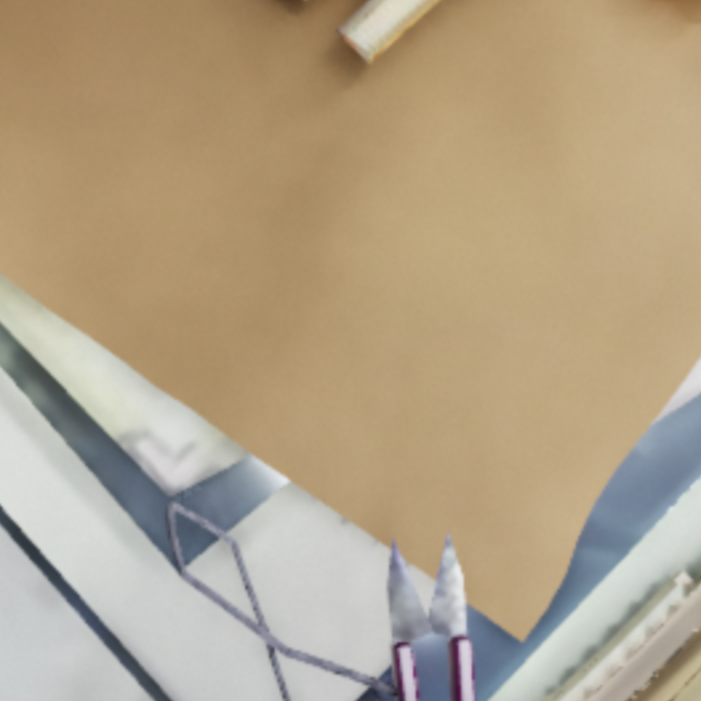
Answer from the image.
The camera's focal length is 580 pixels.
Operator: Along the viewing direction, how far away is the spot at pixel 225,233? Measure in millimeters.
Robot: 232 mm
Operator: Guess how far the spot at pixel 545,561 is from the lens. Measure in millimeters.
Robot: 226 mm
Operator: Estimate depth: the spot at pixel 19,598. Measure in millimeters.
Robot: 224 mm
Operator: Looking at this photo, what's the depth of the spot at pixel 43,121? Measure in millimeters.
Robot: 226 mm
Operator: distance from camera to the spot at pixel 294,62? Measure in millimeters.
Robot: 244 mm
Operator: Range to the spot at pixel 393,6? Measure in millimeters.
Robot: 229 mm
